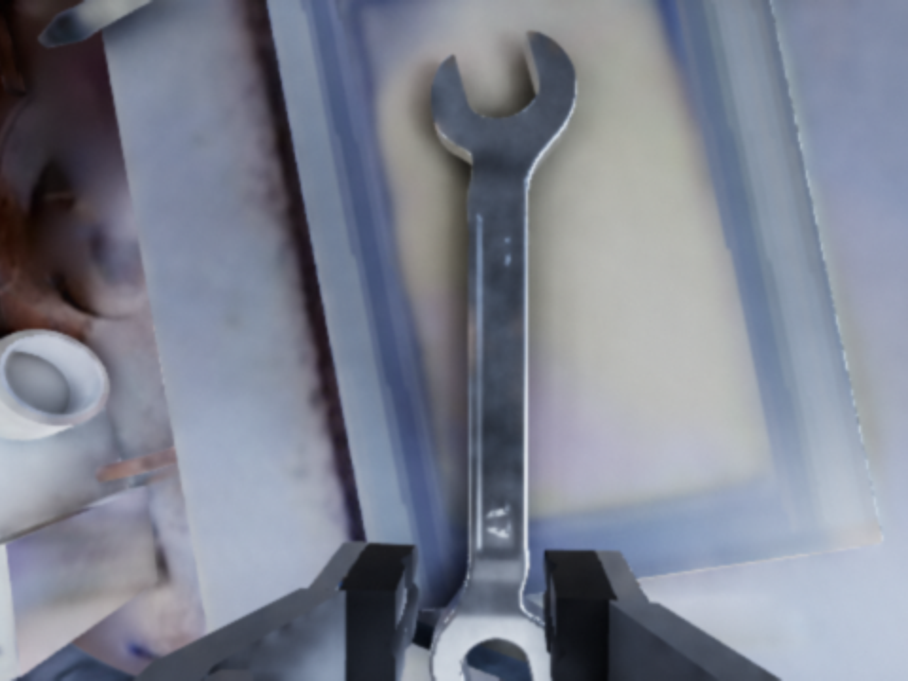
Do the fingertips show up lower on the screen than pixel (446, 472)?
Yes.
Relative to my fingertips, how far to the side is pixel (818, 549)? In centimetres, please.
Probably 9.0 centimetres right.
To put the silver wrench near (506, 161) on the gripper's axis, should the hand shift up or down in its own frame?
Move up.
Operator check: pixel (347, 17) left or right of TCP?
Left for pixel (347, 17).
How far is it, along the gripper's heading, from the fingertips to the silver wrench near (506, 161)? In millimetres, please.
Around 23 millimetres to go.
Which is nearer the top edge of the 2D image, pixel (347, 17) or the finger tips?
Pixel (347, 17) is closer to the top edge than the finger tips.
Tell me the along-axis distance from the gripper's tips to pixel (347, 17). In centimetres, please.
Looks like 3.2 centimetres.
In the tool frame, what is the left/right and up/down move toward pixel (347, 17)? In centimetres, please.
Move 4.0 centimetres left and 14.1 centimetres up.
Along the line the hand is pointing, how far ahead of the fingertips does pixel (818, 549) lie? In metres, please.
About 0.029 metres, forward only.
